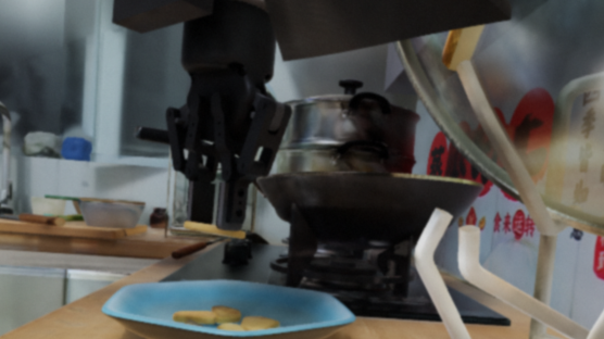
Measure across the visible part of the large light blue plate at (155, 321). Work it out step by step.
Actual size ≈ 18.3 cm
Edge pixels: (110, 318), (356, 318)
Apparent size = 356 − 110 = 246 px
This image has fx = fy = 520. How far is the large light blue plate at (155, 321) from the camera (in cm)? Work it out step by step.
Distance = focal length × actual size ÷ apparent size = 520 × 18.3 ÷ 246 = 38.7 cm
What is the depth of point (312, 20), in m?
0.287
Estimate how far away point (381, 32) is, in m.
0.260
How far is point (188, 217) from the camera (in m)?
0.434
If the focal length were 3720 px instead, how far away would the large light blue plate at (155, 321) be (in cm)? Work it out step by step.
Distance = focal length × actual size ÷ apparent size = 3720 × 18.3 ÷ 246 = 276.7 cm
